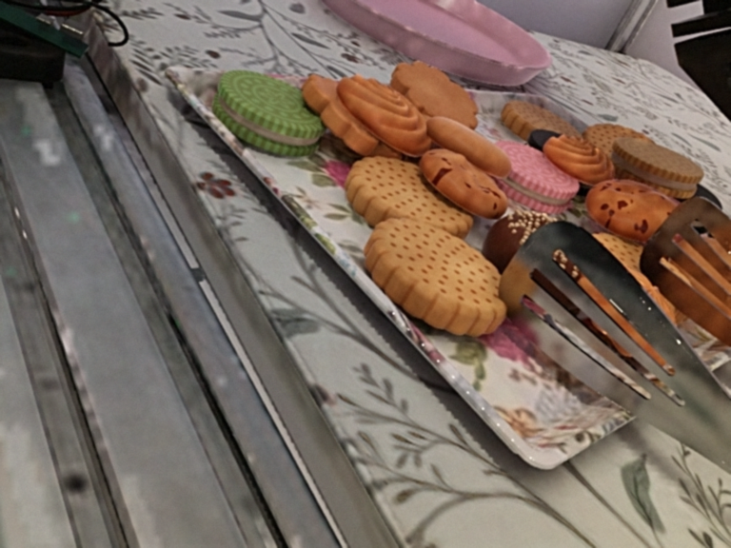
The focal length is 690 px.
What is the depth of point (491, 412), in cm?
17.7
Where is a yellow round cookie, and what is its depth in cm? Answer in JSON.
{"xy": [453, 276], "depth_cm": 21.8}
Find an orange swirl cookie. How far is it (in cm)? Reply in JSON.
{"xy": [383, 109], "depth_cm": 27.1}
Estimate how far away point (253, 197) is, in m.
0.243
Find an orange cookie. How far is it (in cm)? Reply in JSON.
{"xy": [476, 196], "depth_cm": 26.0}
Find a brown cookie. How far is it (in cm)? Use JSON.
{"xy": [638, 205], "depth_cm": 30.4}
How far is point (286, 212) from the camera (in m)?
0.243
